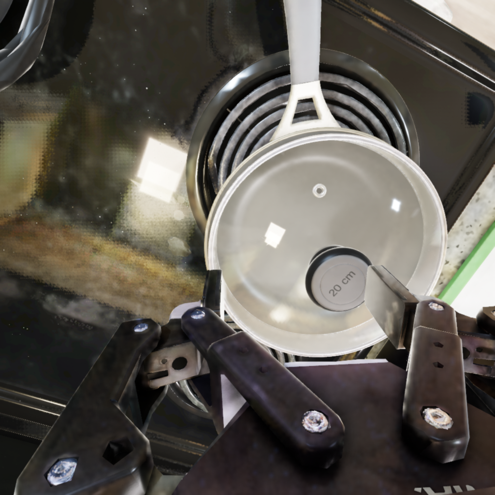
you're the gripper. is the stove burner coil at pixel (242, 149) less than 96 mm from your fingertips?
[A] No
[B] Yes
A

Tool tip moves 300 mm along its heading. Still short of point (464, 51) afterwards?
[A] Yes
[B] No
B

how far in front of the tool tip is point (69, 175), along the approach
[A] 90 mm
[B] 188 mm
B

